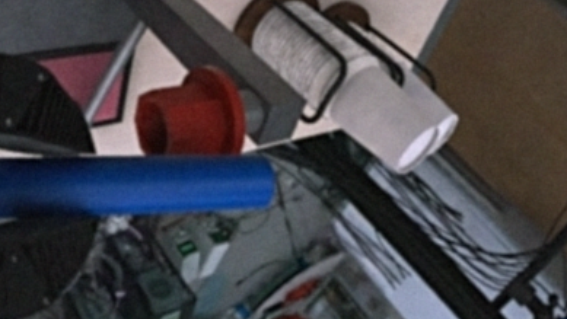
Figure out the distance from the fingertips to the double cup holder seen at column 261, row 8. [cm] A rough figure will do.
approximately 32 centimetres
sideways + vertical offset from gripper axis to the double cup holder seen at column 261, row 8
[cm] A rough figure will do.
right: 4 centimetres / up: 16 centimetres
